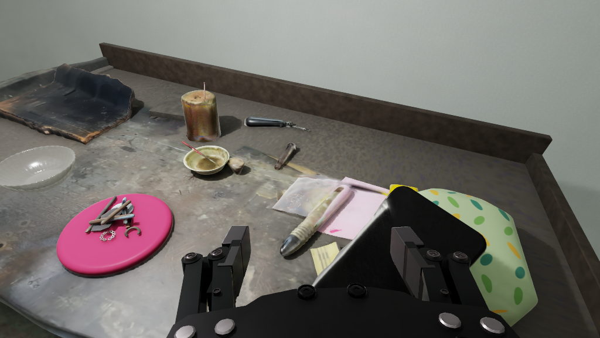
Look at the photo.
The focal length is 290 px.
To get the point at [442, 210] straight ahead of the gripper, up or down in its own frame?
Down.
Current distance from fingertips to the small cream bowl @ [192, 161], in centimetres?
37.2 cm.
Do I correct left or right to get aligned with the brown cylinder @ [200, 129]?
Left.
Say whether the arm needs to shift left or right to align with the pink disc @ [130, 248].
Left.
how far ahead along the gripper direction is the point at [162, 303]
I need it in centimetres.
11.5 cm.
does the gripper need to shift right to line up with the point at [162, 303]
No.
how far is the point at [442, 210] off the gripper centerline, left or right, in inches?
Right: 4.3 in.
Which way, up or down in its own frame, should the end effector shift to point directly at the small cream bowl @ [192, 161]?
Down.
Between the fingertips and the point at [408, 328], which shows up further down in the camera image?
The point at [408, 328].
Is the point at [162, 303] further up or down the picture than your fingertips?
Down.
